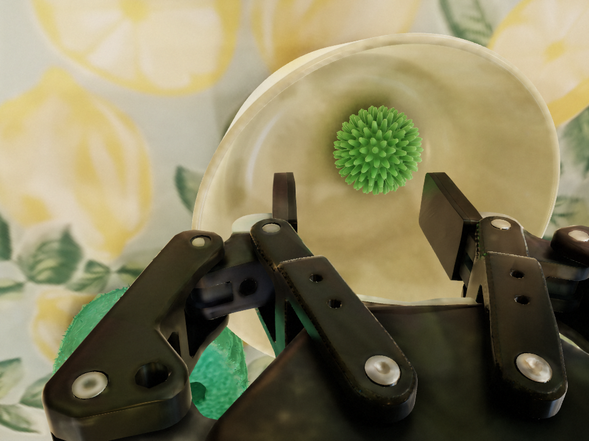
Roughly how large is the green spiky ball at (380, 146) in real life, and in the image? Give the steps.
Physical span ≈ 3.8 cm
Edges: (346, 182), (408, 119)
Span in pixels = √((408 - 346)² + (182 - 119)²) = 88 px
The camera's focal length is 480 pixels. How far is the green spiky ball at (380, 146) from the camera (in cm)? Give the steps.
Distance from the camera = focal length × physical span / span in pixels = 480 × 3.8 / 88 = 20.7 cm
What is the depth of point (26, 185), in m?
0.210
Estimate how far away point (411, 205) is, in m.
0.250
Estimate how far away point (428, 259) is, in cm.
24.2
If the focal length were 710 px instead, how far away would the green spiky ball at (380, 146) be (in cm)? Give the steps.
Distance from the camera = focal length × physical span / span in pixels = 710 × 3.8 / 88 = 30.7 cm
